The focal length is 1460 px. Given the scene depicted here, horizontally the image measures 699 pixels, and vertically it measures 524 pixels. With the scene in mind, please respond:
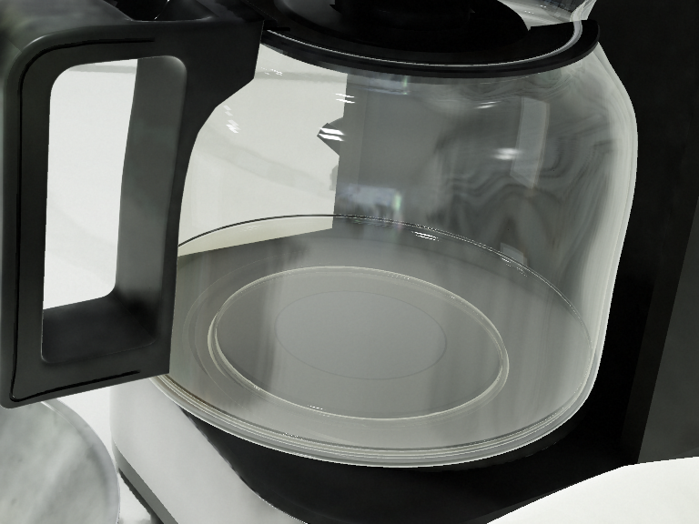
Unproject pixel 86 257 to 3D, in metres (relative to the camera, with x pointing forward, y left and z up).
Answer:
(0.523, 0.094, 0.001)

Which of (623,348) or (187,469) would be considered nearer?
(187,469)

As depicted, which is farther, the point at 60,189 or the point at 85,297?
the point at 60,189

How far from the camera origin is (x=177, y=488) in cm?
37.3

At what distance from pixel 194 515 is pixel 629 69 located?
16.0 centimetres

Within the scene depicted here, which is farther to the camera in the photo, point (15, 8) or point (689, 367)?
point (689, 367)

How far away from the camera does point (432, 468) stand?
344 millimetres

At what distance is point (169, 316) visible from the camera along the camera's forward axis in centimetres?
33.6

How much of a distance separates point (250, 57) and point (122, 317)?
7.3 centimetres

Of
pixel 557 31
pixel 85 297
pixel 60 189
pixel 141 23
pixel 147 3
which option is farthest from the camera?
pixel 60 189

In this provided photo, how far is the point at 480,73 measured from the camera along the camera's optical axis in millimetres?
310

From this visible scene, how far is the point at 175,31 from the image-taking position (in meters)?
0.303

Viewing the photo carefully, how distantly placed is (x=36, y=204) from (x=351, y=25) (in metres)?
0.082

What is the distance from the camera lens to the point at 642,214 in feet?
1.259

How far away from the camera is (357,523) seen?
12.80 inches

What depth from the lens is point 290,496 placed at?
0.331 metres

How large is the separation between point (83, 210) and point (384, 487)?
254mm

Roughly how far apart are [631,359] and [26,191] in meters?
0.175

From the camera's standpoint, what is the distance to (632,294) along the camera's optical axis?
0.392m

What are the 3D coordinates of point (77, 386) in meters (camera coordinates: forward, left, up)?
(0.331, 0.062, -0.028)

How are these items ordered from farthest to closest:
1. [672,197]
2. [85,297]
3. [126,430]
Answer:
[85,297]
[126,430]
[672,197]

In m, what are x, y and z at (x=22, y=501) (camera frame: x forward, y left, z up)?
(0.382, 0.085, -0.063)

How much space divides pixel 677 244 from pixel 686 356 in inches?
1.31
